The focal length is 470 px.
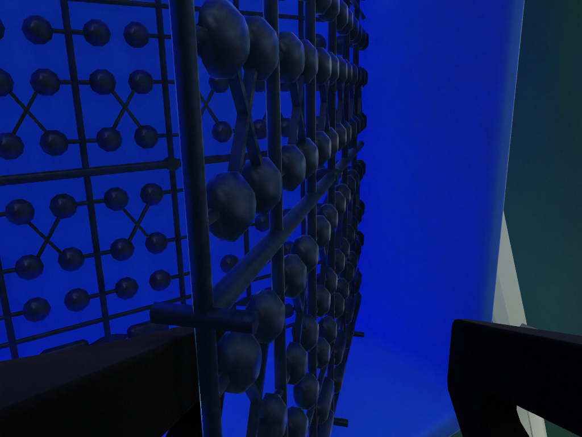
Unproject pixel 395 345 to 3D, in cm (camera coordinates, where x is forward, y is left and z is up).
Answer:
(23.4, -5.2, -6.3)

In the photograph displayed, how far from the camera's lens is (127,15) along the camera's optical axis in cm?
16.7

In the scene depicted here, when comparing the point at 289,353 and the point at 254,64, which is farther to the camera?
the point at 289,353

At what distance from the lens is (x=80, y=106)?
0.159 metres

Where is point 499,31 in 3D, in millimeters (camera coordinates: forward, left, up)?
(171, -76, 68)

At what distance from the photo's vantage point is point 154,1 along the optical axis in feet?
0.563

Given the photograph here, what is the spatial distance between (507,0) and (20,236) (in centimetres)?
19.1

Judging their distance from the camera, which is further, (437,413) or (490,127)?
(437,413)

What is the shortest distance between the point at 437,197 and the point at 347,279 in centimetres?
5.5

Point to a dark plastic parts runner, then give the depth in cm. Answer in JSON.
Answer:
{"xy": [99, 81], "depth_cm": 15.8}

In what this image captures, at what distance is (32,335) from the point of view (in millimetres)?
166

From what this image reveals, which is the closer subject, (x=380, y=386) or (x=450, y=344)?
(x=450, y=344)

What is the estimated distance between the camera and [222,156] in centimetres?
19.1

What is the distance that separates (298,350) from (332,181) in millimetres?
52

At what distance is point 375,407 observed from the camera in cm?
20.4

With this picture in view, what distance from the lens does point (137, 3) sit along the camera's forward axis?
16.2cm

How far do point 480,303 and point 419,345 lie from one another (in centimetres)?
4.1

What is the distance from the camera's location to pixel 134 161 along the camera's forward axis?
0.179 meters
